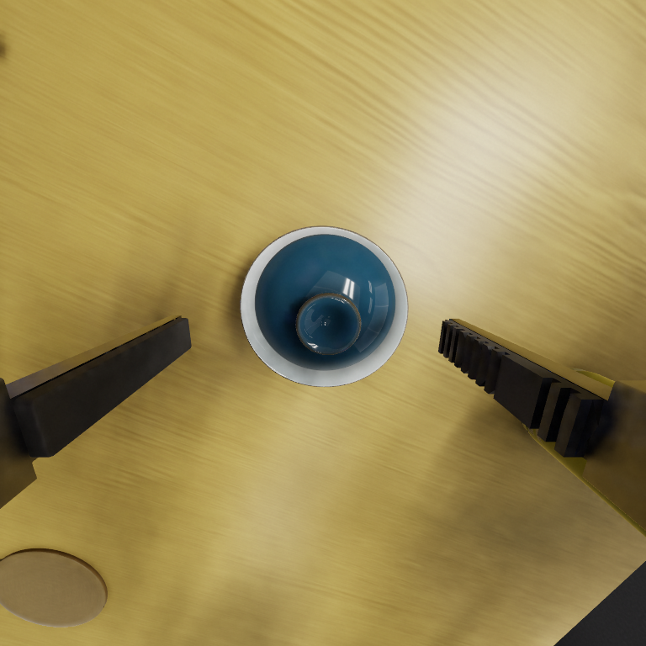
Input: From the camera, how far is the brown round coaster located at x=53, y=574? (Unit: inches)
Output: Its depth is about 9.4 inches.
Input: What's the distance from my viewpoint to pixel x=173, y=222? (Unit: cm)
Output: 16.5 centimetres from the camera.
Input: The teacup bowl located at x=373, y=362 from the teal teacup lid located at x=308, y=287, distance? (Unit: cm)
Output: I'd say 5.6 centimetres.
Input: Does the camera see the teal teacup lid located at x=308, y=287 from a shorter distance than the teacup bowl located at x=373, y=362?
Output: Yes.
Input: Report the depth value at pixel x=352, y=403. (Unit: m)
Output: Roughly 0.202 metres.
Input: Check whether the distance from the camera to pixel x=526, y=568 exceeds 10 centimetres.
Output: Yes.
